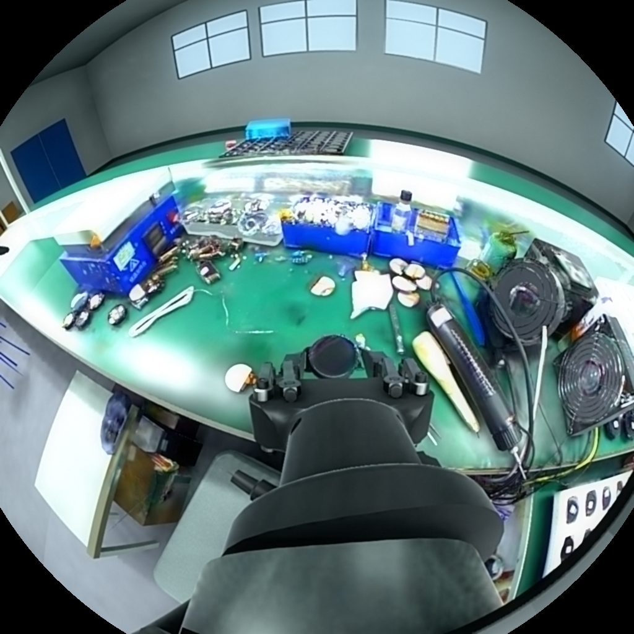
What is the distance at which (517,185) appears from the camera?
0.700 m

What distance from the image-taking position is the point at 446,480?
0.036 meters

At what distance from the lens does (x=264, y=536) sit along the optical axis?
3.1 centimetres

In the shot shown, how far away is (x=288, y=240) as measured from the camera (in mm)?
415

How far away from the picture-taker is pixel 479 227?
1.557 feet

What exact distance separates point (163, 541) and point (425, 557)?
1.236 meters

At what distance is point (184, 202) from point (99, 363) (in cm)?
47.5

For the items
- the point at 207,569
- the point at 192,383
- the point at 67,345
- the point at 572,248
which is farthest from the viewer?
the point at 572,248

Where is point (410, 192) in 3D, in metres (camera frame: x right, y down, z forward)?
(0.141, -0.189, 0.337)

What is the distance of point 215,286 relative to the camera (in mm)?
377

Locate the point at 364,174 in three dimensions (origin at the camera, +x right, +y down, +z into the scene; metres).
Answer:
(0.131, -0.394, 0.623)

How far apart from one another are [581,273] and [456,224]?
0.970 feet

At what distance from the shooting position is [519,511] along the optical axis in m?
0.514

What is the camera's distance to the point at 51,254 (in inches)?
21.00

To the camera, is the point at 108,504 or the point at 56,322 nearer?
the point at 56,322

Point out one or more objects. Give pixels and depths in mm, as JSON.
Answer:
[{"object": "blue parts bin", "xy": [322, 241], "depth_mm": 400}, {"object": "hot plate", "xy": [109, 241], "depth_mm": 315}, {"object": "cooling fan", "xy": [595, 377], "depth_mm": 178}, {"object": "black electric screwdriver", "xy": [499, 429], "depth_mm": 205}]

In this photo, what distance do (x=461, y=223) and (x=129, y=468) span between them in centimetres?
122.2

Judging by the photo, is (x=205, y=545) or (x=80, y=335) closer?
(x=80, y=335)
